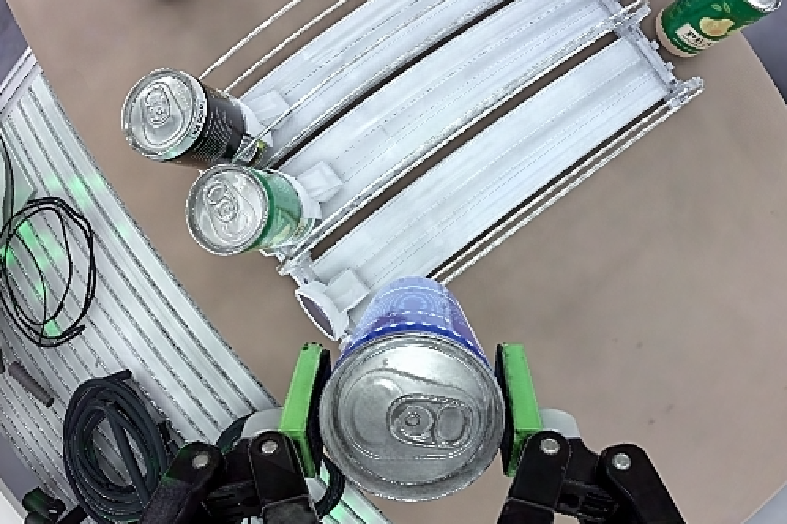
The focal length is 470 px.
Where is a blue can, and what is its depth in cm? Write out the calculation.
Position in the image: (395, 365)
Endpoints: (321, 438), (485, 356)
Span in pixels = sqrt((485 - 321)**2 + (438 - 356)**2) = 183 px
Actual span ~ 5.1 cm
Distance = focal length * actual span / span in pixels = 470 * 5.1 / 183 = 13.1 cm
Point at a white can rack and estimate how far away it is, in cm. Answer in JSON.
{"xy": [576, 114], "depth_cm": 35.9}
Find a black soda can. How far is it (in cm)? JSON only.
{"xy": [172, 106], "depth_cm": 23.3}
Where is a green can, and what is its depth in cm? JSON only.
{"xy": [272, 213], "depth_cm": 25.5}
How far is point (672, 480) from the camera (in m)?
0.432
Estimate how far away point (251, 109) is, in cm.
33.0
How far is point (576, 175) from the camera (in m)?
0.378
